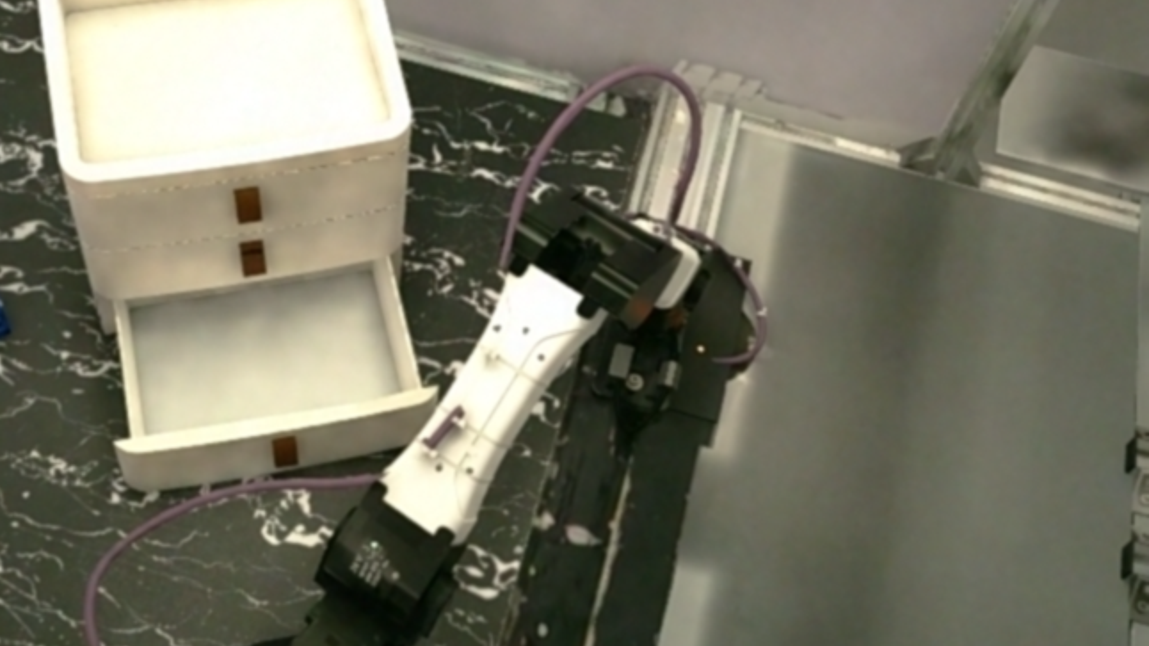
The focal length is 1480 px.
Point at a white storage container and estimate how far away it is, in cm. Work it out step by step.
Location: (175, 169)
Endpoints: (78, 232), (405, 188)
Span in the image = sqrt((405 - 78)^2 + (232 - 188)^2) = 330 px
Real span: about 26.5 cm
Depth = focal length * real span / span in the image = 1480 * 26.5 / 330 = 118.8 cm
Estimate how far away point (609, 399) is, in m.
1.328
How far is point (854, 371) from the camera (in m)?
1.372
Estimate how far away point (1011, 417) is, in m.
1.358
